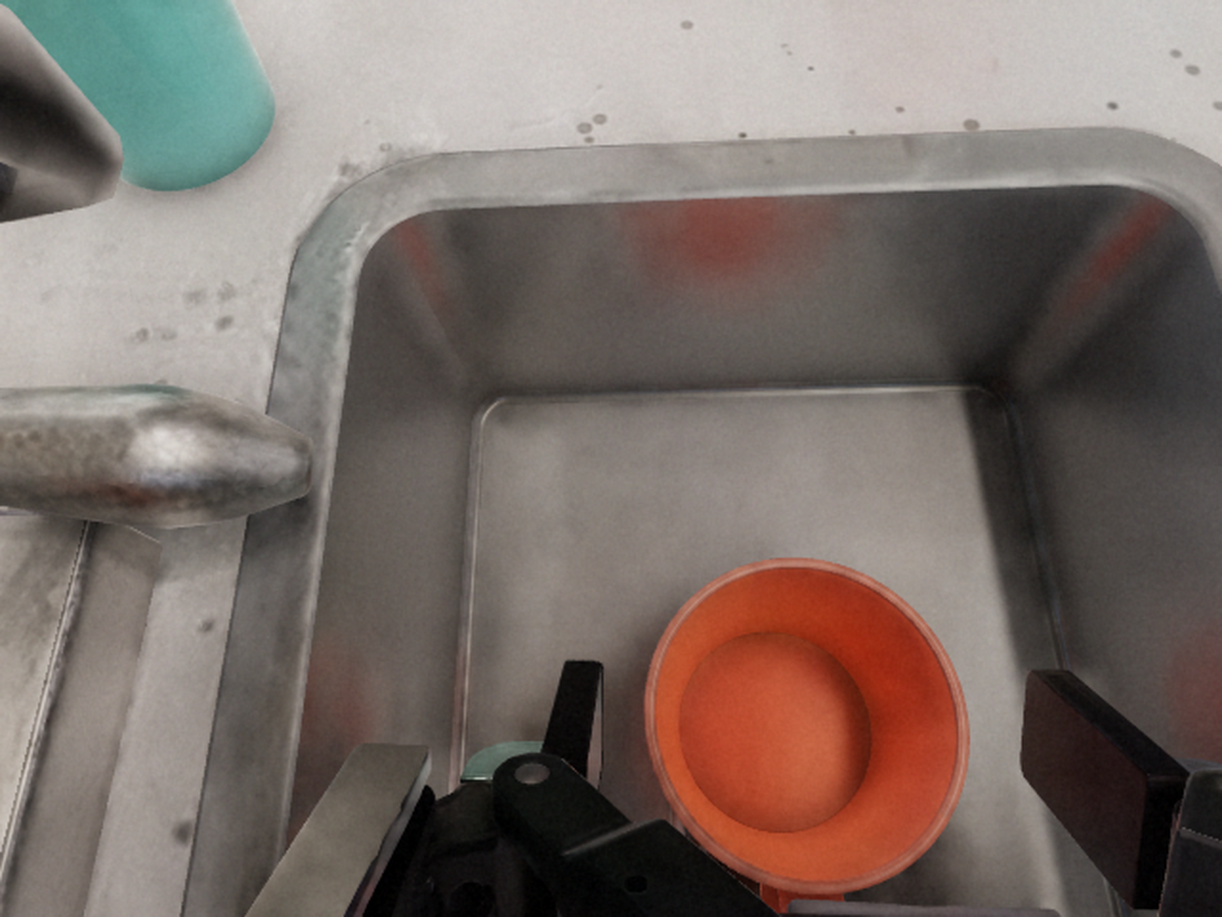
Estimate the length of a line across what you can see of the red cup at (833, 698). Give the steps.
Physical size ≈ 5.8 cm
Endpoints: (695, 837), (918, 614)
Size in the image = √((918 - 695)² + (837 - 614)²) = 315 px
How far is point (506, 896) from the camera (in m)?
0.106
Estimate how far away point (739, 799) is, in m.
0.175
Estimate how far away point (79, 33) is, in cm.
12.7
